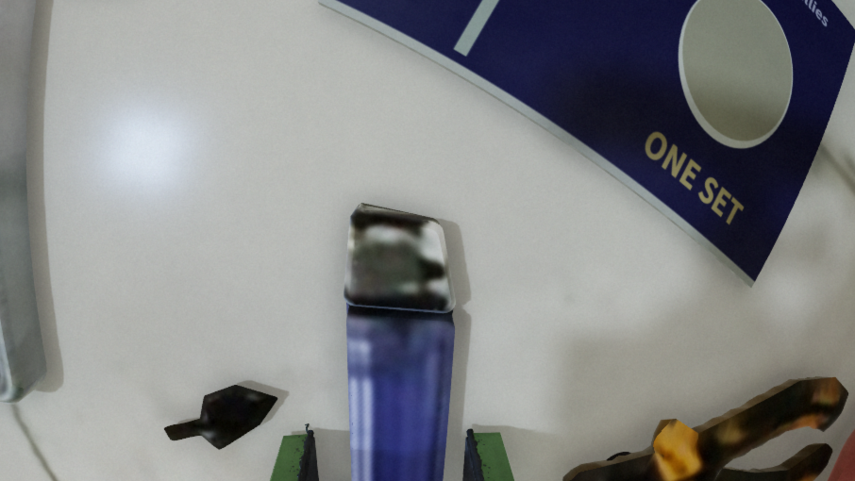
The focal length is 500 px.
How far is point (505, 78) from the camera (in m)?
0.099
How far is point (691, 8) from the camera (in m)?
0.092
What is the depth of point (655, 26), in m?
0.094
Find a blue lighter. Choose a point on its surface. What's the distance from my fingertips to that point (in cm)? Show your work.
Where the fingertips would meet: pixel (392, 462), depth ≈ 12.6 cm
Blue lighter: pixel (391, 303), depth ≈ 10.5 cm
Ahead = object depth - fingertip depth = 10.5 - 12.6 = -2.1 cm
Right of the fingertips ≈ 0.0 cm
Down from the fingertips ≈ -4.2 cm
Straight-line distance = √(ahead² + right² + down²) = √((-2.1)² + 0.0² + (-4.2)²) = 4.7 cm
